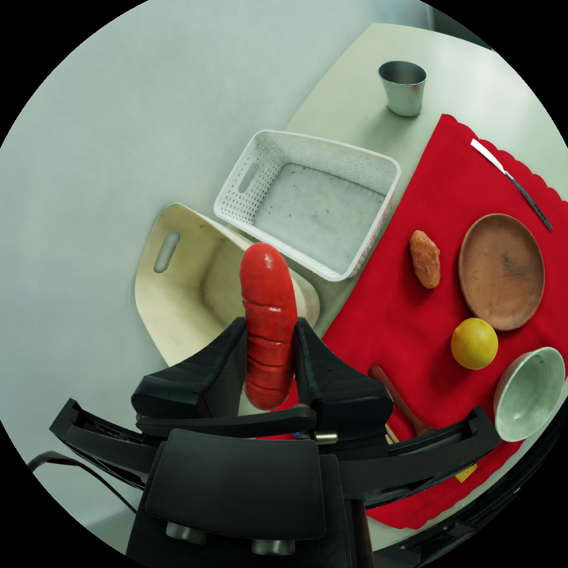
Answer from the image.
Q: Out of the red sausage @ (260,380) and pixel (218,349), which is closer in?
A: pixel (218,349)
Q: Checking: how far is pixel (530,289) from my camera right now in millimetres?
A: 151 millimeters
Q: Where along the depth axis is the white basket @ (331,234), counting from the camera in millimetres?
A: 294 millimeters
